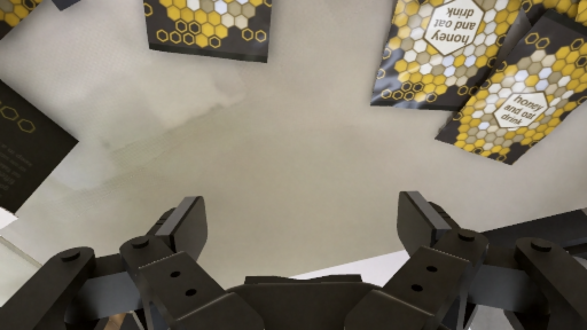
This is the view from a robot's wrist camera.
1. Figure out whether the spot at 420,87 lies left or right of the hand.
Right
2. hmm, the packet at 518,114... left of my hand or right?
Right
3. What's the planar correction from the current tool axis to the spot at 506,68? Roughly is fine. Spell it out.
Right: five inches / up: two inches
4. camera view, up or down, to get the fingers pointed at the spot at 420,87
Up
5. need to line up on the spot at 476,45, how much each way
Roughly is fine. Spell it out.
Right: four inches / up: three inches
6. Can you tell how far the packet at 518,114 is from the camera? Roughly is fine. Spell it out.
Nine inches
